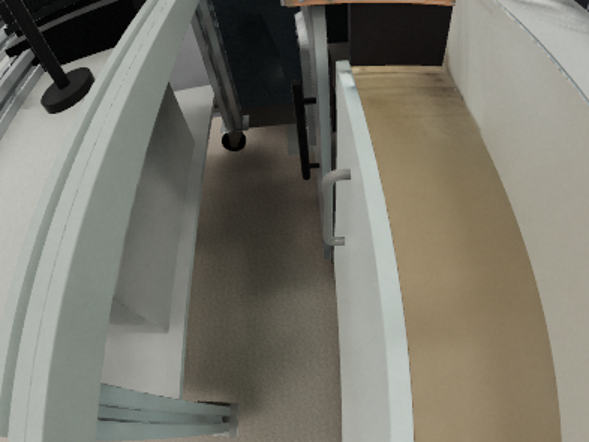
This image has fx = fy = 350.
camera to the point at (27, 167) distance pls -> About 0.230 m
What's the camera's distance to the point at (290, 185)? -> About 0.778 m
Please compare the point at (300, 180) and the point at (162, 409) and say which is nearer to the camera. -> The point at (162, 409)
